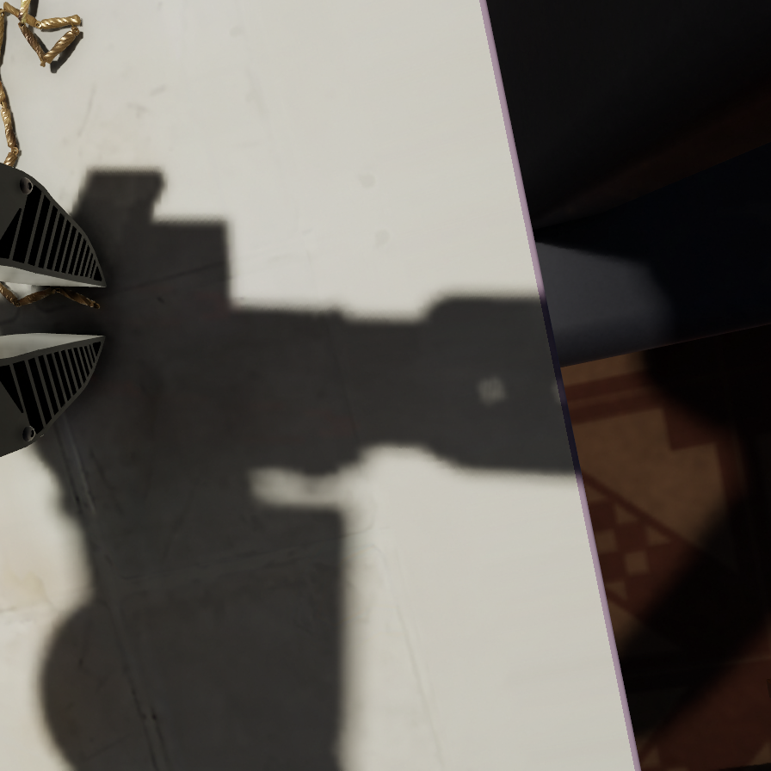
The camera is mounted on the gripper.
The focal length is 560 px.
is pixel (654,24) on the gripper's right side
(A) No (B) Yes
(B)
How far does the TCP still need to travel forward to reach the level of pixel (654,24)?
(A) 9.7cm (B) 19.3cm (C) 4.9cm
(C)
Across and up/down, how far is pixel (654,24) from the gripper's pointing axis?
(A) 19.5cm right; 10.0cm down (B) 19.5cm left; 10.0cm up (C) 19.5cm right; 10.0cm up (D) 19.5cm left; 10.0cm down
(C)
